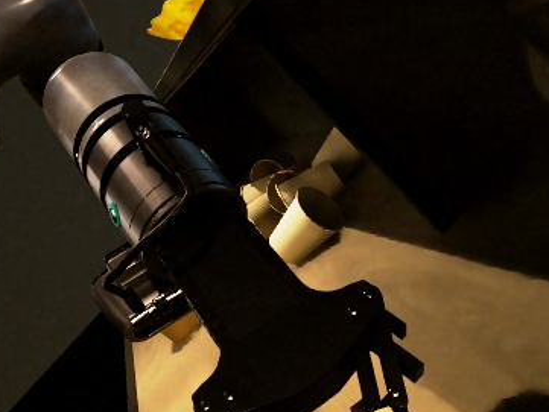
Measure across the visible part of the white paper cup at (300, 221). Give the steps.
Real size ≈ 6.2 cm
Opposite edges: (289, 206), (319, 245)
Size in the image = √((319 − 289)² + (245 − 206)²) = 49 px
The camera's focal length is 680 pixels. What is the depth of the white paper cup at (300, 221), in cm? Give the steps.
Depth = focal length × real size ÷ size in the image = 680 × 6.2 ÷ 49 = 86.0 cm
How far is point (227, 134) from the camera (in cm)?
178.1
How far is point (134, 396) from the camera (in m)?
1.074
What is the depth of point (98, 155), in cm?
33.4
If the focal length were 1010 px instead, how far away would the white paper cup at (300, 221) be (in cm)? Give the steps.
Depth = focal length × real size ÷ size in the image = 1010 × 6.2 ÷ 49 = 127.8 cm
